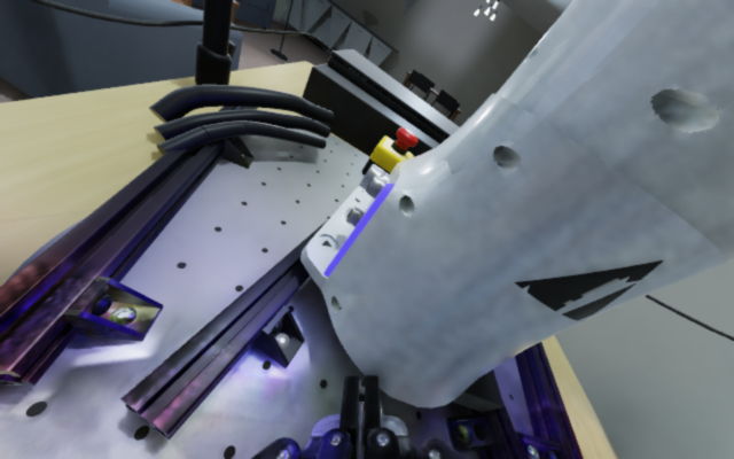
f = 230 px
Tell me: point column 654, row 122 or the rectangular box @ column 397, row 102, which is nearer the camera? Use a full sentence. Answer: The nearer to the camera, of point column 654, row 122 and the rectangular box @ column 397, row 102, is point column 654, row 122.
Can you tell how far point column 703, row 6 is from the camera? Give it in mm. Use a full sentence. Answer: The estimated depth of point column 703, row 6 from the camera is 53 mm.
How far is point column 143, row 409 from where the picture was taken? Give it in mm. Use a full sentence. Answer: Along the camera's viewing axis, point column 143, row 409 is 98 mm out.
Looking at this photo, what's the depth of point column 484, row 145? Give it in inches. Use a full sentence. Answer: Point column 484, row 145 appears at a camera distance of 3.6 in.
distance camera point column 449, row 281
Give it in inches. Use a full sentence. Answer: The range from the camera to point column 449, row 281 is 4.0 in.
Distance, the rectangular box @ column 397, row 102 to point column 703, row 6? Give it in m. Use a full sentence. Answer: The distance separating the rectangular box @ column 397, row 102 and point column 703, row 6 is roughly 0.471 m.
